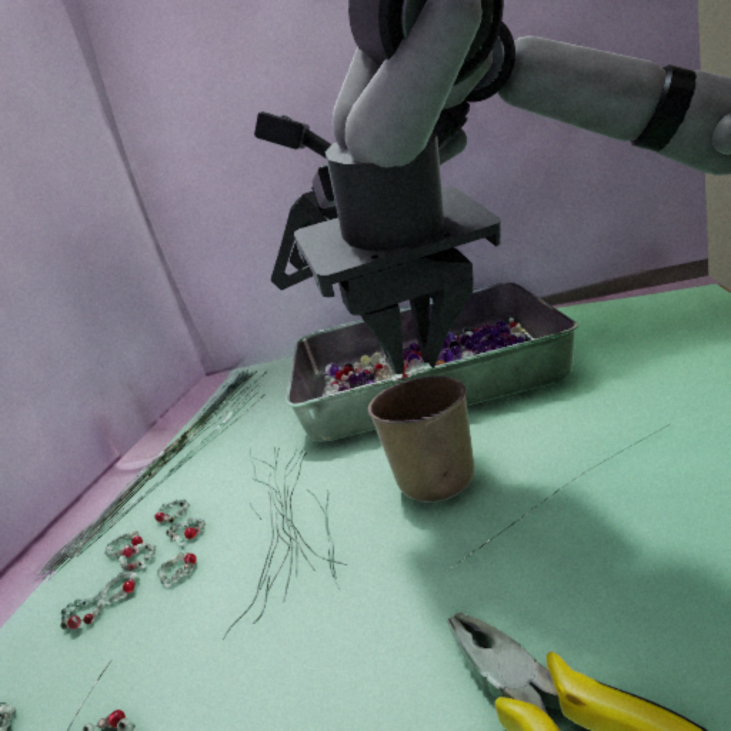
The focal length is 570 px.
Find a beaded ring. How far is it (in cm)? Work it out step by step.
Location: (104, 588)
Opposite edges: (105, 600), (133, 572)
Span in the image = √((133 − 105)² + (600 − 572)²) = 40 px
Physical span ≈ 2.4 cm
Distance = focal length × physical span / span in the image = 570 × 2.4 / 40 = 34.2 cm
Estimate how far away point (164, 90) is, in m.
0.636
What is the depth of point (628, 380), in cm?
46.1
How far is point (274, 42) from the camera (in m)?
0.603
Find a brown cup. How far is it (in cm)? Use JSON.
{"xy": [406, 427], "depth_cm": 34.7}
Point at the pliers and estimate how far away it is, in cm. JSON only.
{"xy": [590, 701], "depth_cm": 21.1}
